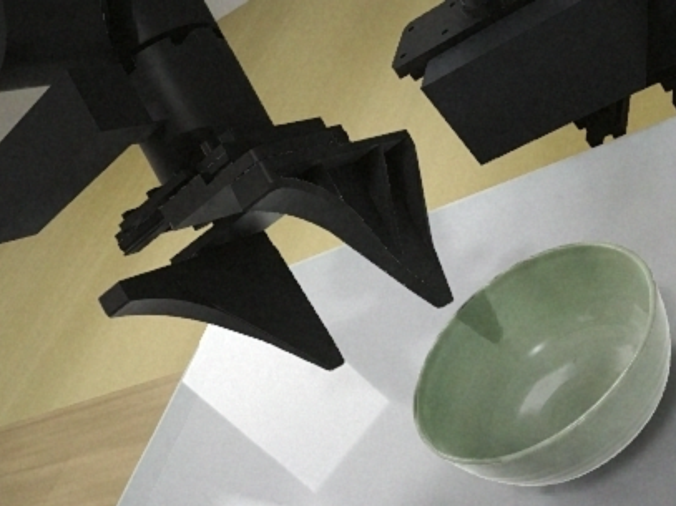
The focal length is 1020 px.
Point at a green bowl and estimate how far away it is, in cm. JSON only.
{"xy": [524, 400], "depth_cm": 52.9}
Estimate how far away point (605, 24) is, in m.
0.686
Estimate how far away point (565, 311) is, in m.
0.531
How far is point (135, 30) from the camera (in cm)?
42.8
